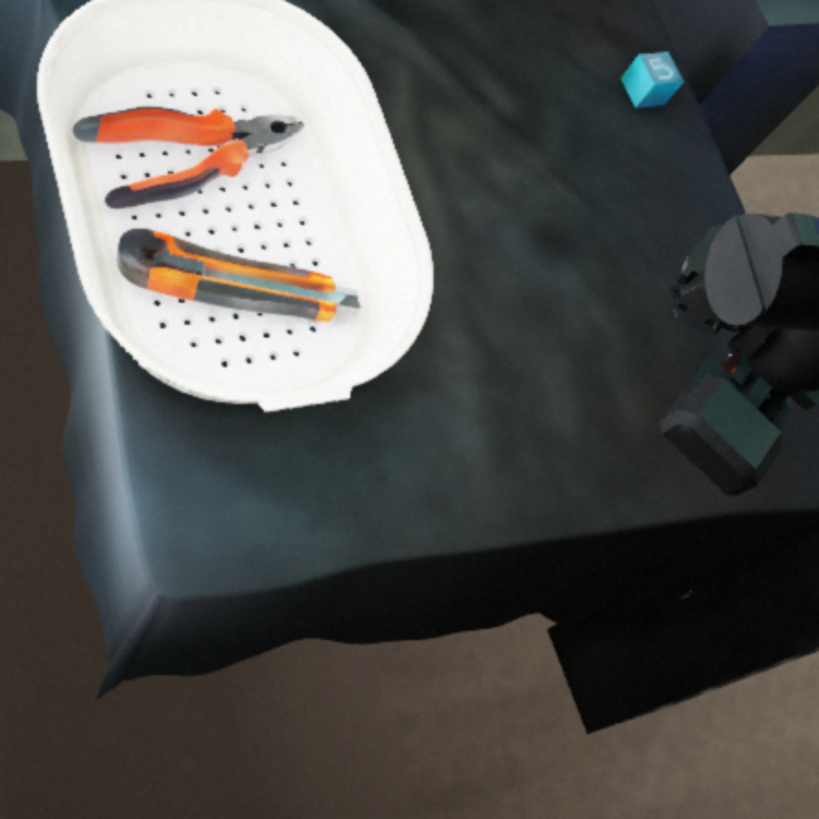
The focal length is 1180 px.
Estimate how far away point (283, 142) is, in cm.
80.5
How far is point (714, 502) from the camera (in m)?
0.795
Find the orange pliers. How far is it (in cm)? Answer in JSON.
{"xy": [283, 131], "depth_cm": 80.9}
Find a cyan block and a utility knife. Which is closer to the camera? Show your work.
Cyan block: pixel (661, 83), depth ≈ 92.1 cm
Utility knife: pixel (225, 284), depth ≈ 73.1 cm
Depths: 73.1 < 92.1
Answer: utility knife
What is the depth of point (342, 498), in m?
0.714
